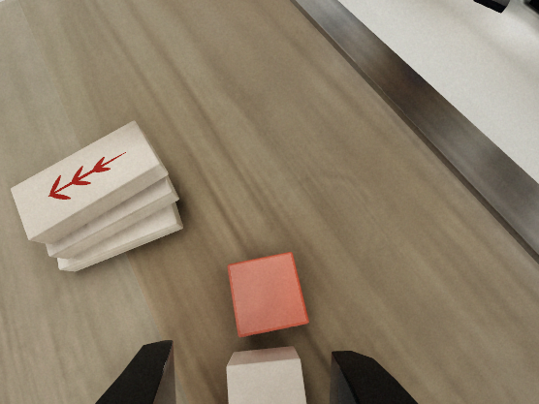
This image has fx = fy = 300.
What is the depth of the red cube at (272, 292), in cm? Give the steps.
Real size ≈ 2.9 cm
Opposite edges: (232, 301), (300, 287)
Size in the image = √((300 − 232)² + (301 − 287)²) = 69 px
Depth = focal length × real size / size in the image = 300 × 2.9 / 69 = 12.6 cm
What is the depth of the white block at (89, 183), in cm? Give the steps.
Real size ≈ 6.2 cm
Opposite edges: (22, 221), (154, 148)
Size in the image = √((154 − 22)² + (221 − 148)²) = 151 px
Depth = focal length × real size / size in the image = 300 × 6.2 / 151 = 12.3 cm
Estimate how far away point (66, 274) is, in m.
0.159
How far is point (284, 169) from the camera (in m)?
0.174
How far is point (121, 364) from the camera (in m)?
0.142
